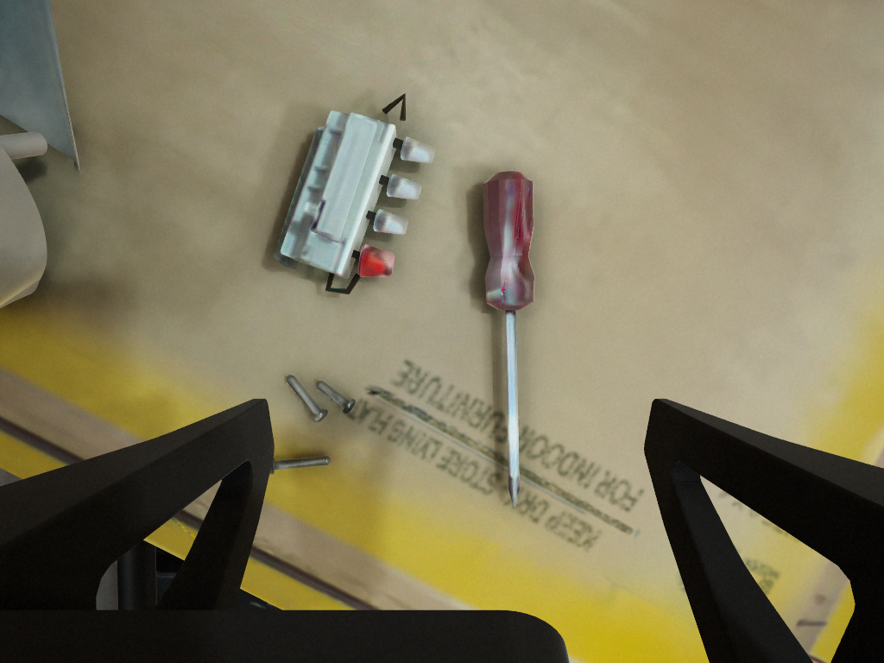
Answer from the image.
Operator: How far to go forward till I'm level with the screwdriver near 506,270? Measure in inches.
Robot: Approximately 4.4 in.
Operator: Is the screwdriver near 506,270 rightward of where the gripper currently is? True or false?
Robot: True.
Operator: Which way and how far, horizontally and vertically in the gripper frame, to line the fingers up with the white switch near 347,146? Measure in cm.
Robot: Move 4.0 cm left and 4.2 cm up.
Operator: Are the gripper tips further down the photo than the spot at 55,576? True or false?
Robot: False.
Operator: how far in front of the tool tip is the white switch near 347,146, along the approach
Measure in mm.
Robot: Around 121 mm forward.
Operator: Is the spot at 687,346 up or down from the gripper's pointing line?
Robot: Move down.
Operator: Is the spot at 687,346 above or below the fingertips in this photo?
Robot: The spot at 687,346 appears above the fingertips in the photo.
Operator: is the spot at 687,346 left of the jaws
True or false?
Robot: False.
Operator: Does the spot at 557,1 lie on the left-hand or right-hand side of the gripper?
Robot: Confirmed: right.
